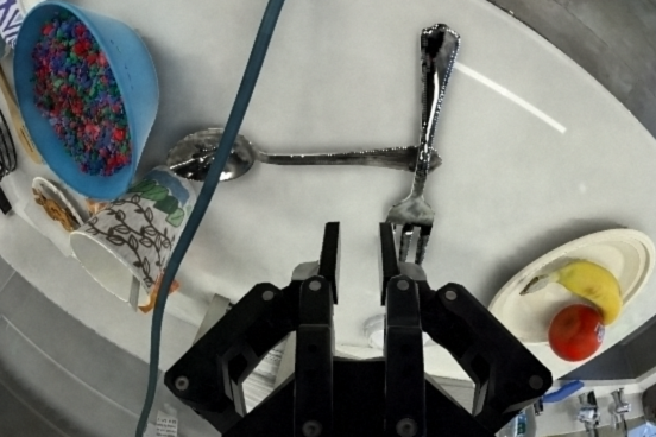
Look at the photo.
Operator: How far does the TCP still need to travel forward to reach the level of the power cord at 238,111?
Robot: 1.3 in.
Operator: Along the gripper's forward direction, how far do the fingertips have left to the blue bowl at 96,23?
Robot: 1.8 in.
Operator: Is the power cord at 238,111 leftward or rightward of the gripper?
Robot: Left.
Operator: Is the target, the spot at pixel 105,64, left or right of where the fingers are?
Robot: Left.
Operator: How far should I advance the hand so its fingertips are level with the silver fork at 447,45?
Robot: 2.9 in.
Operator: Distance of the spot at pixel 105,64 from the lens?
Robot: 6.1 in.
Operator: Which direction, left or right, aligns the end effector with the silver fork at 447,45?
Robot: Right.
